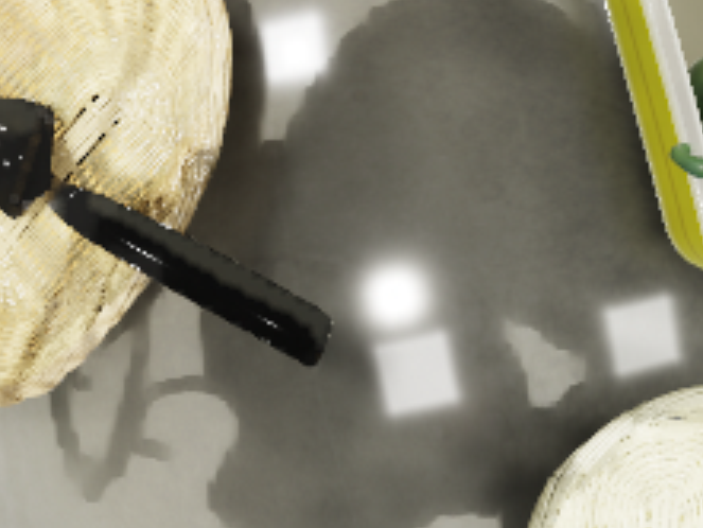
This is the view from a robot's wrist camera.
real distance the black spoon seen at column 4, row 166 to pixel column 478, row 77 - 0.229 meters
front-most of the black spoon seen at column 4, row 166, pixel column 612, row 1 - pixel column 612, row 1
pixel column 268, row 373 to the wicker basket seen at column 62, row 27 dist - 0.186 meters
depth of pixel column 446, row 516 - 0.254 meters
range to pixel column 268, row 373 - 0.257 meters
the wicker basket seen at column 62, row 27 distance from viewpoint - 0.242 meters
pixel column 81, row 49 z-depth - 0.253 meters
